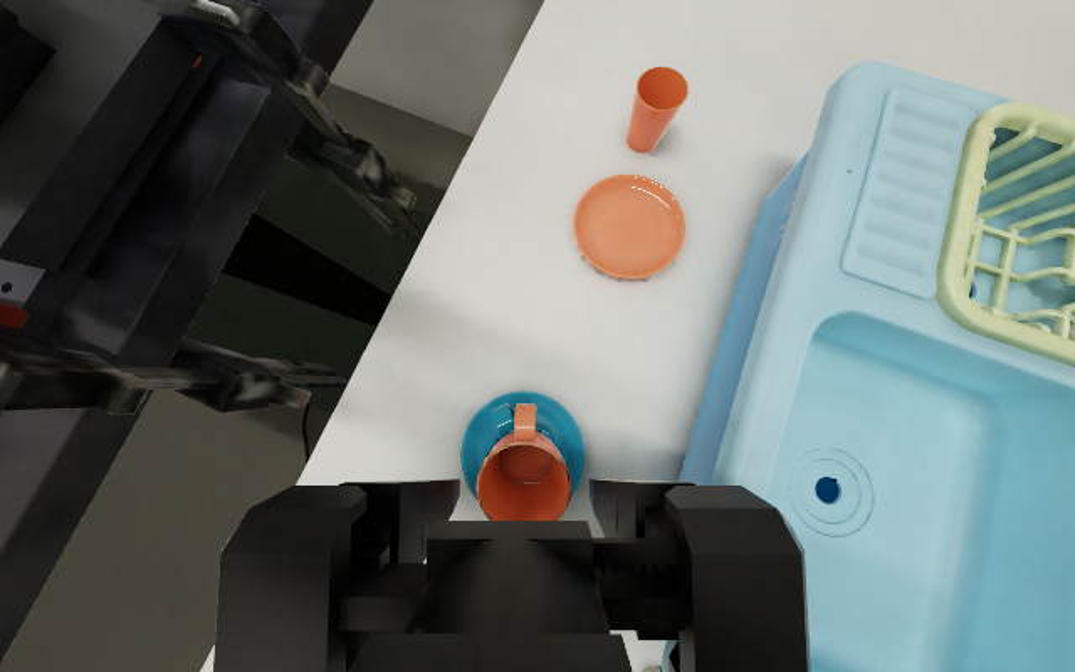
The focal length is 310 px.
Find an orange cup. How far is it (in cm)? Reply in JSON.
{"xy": [524, 481], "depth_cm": 23.0}
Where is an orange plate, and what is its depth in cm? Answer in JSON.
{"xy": [629, 225], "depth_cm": 28.3}
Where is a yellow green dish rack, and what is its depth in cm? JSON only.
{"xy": [958, 239], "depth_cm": 16.8}
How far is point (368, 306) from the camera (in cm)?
55.9
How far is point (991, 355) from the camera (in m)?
0.168
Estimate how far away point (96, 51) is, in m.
0.152
